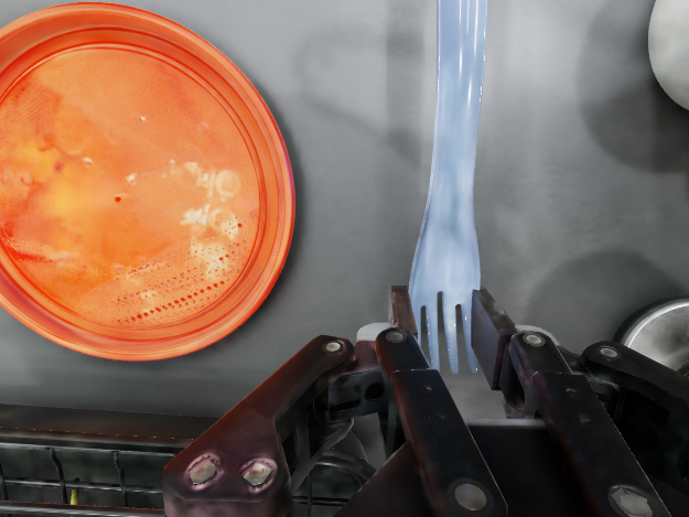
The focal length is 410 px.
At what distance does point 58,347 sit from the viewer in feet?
0.717

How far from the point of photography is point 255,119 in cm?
18.3

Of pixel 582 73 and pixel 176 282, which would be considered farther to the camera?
pixel 176 282

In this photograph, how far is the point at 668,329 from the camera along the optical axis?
188 millimetres

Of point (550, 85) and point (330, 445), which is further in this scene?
point (550, 85)

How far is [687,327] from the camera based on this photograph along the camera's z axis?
18.7 cm

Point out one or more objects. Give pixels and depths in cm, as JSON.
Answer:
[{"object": "blue plastic fork", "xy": [454, 256], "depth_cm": 15.7}, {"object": "black plate rack", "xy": [20, 481], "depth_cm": 19.0}, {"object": "orange plate", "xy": [112, 118], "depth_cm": 18.2}]

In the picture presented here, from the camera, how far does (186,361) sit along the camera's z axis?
0.715 feet

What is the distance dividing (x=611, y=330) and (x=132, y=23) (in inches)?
10.21

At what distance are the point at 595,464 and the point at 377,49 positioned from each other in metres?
0.165

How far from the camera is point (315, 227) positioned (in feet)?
0.645

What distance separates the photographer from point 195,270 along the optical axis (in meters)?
0.200

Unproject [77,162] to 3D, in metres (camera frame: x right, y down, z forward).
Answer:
(-0.120, -0.043, 0.188)

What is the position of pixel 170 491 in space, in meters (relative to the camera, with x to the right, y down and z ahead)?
(-0.030, 0.040, 0.074)

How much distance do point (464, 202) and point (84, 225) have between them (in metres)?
0.171

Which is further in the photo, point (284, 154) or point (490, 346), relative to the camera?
point (284, 154)

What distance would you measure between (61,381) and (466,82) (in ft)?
0.798

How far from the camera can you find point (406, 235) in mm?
196
